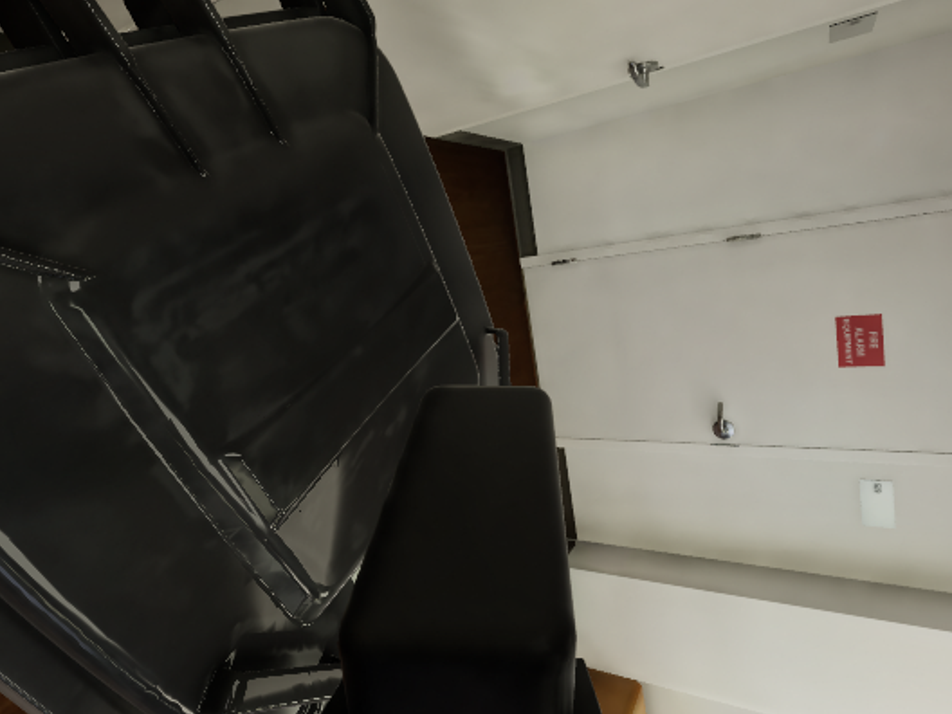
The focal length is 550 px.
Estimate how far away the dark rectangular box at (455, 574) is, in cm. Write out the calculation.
True size ~ 4.7 cm
Endpoints: (357, 574), (569, 574)
Size in the image = 569 - 357 = 212 px
Depth = focal length * true size / size in the image = 550 * 4.7 / 212 = 12.2 cm
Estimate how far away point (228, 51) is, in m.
0.344
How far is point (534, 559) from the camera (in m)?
0.125
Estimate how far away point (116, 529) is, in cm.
27.8
